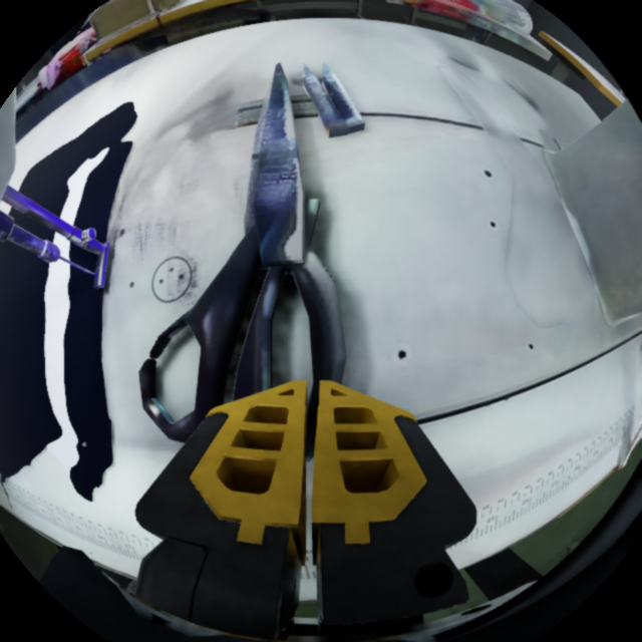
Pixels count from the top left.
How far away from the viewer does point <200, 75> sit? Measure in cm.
The camera is separated from point <200, 75> by 14.9 centimeters.
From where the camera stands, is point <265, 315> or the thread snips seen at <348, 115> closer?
Between point <265, 315> and the thread snips seen at <348, 115>, the one more in the foreground is point <265, 315>.
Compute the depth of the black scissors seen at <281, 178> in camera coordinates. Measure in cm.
From where the picture was taken, the black scissors seen at <281, 178> is about 10.9 centimeters away.
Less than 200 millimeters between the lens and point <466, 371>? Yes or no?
Yes
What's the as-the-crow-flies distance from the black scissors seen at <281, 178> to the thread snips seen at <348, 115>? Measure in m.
The direct distance between the black scissors seen at <281, 178> and the thread snips seen at <348, 115> works out to 0.070 meters.
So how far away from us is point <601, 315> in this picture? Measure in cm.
In camera coordinates, point <601, 315> has a depth of 11.7 centimeters.
